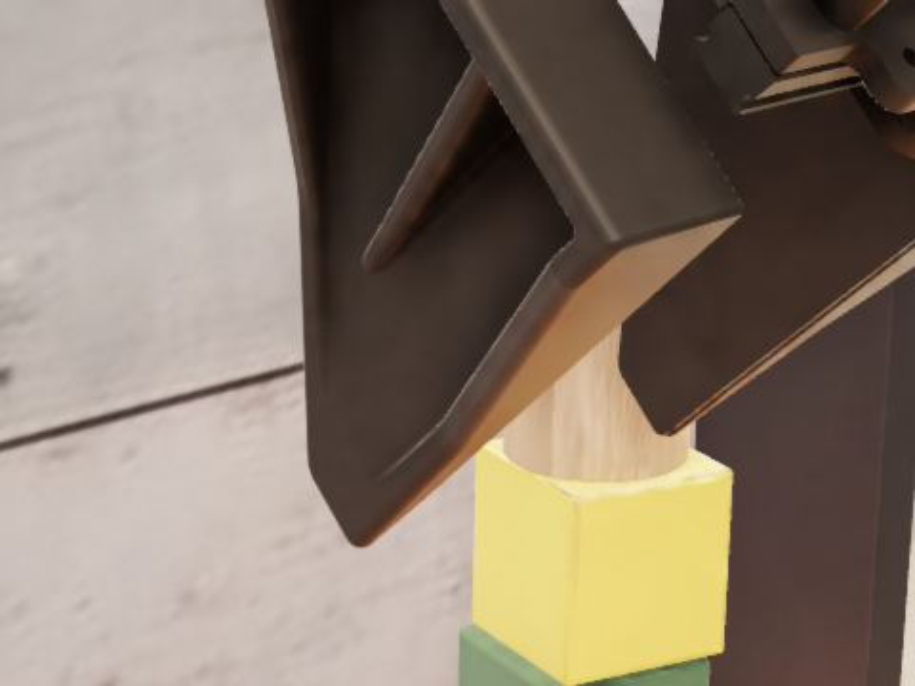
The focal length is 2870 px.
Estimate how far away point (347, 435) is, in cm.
33.4
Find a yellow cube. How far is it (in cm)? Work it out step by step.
Location: (656, 589)
Edge pixels: (472, 559), (728, 571)
Size in pixels = sqrt((728 - 472)^2 + (571 - 559)^2) = 256 px
Real size: about 3.9 cm
Distance from the camera = focal length * real size / size in pixels = 2870 * 3.9 / 256 = 43.7 cm
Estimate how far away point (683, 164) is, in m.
0.286
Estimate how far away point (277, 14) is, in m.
0.312
